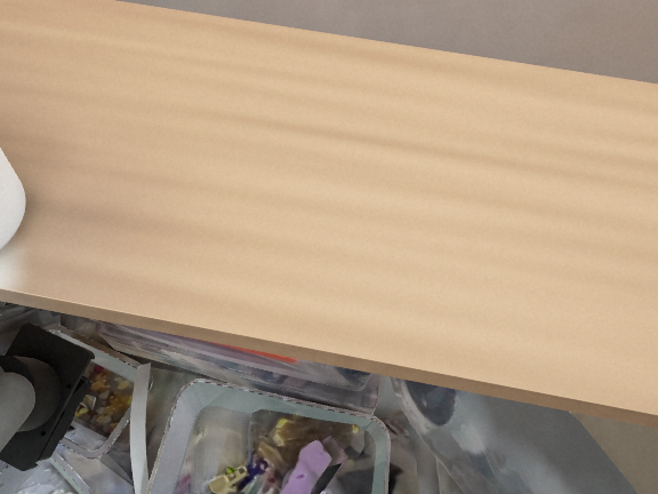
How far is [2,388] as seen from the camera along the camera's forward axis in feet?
1.169

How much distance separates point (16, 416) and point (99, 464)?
0.611ft

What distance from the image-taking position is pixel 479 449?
18.92 inches

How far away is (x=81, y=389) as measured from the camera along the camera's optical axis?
445 mm

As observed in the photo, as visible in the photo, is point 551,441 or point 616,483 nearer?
point 616,483

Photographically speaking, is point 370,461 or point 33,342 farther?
point 370,461

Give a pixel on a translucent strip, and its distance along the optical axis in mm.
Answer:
(138, 412), 483 mm

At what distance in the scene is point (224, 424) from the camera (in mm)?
545

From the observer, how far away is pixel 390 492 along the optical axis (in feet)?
1.670

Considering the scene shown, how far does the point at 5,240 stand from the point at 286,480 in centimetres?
35.8

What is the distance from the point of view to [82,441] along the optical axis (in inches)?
20.46

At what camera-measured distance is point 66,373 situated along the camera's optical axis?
42.8cm

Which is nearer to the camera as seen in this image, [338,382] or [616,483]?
[616,483]

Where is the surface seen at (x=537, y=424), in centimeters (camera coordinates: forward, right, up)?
(46.0, 17.0, -14.6)

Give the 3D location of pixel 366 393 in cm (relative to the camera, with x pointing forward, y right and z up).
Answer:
(52.4, 3.5, -14.1)

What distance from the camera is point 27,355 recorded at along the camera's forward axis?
43.0 centimetres

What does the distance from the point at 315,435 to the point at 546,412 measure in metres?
0.205

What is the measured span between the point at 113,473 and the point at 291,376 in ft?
0.641
